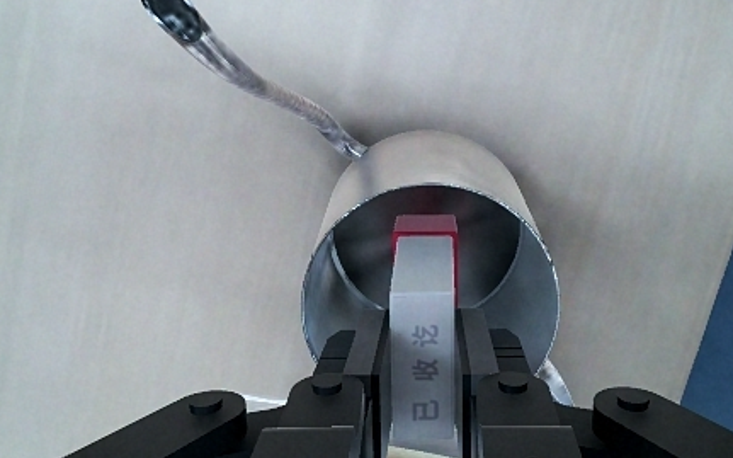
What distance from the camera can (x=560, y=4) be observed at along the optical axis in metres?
0.220

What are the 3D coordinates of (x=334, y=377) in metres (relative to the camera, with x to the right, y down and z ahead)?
(-0.005, 0.024, 0.116)

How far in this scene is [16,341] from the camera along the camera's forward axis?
264 millimetres

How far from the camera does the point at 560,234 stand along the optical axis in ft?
0.786

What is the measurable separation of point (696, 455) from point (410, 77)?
0.165 meters

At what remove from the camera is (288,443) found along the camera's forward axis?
9.0 cm

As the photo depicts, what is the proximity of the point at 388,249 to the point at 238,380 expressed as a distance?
0.247 feet

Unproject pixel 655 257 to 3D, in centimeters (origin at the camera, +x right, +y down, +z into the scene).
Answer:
(10.5, 1.1, 23.9)

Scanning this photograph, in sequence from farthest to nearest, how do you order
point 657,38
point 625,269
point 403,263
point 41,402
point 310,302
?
point 41,402 > point 625,269 > point 657,38 > point 310,302 > point 403,263

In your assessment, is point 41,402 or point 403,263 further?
point 41,402

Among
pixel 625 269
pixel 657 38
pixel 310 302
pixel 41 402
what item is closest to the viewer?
pixel 310 302

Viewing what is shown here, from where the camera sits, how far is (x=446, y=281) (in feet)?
0.481

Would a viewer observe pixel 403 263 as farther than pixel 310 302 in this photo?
No

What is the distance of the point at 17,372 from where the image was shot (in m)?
0.267

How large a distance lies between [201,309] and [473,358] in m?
0.152

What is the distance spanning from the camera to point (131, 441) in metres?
0.102

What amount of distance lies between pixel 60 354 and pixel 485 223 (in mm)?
162

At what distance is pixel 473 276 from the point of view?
24.5cm

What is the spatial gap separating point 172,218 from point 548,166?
0.134 m

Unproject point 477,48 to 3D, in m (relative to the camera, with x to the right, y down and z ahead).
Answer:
(0.038, -0.061, 0.226)

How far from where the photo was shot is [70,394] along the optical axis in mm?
268

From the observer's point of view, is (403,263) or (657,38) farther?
(657,38)

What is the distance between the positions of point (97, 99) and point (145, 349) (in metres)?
0.091
